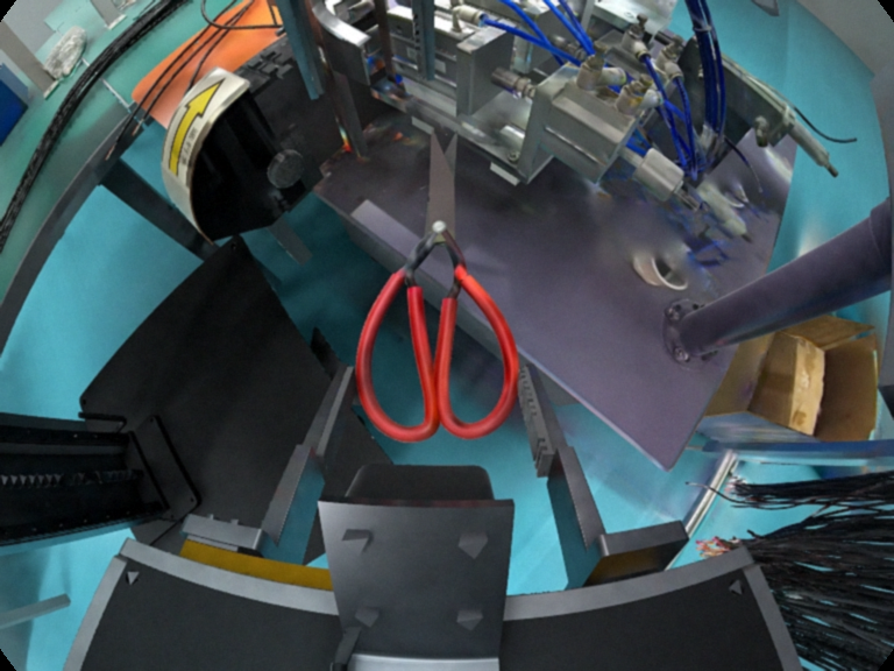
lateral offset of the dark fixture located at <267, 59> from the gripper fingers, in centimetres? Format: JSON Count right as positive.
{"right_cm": -13.8}
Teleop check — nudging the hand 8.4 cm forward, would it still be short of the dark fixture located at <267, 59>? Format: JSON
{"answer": true}
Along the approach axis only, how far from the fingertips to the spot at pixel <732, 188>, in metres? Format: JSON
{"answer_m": 0.243}
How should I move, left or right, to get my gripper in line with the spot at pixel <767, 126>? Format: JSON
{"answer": "right"}
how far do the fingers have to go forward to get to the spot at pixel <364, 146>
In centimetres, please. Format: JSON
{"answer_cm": 24.5}
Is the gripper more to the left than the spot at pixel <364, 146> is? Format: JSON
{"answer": false}
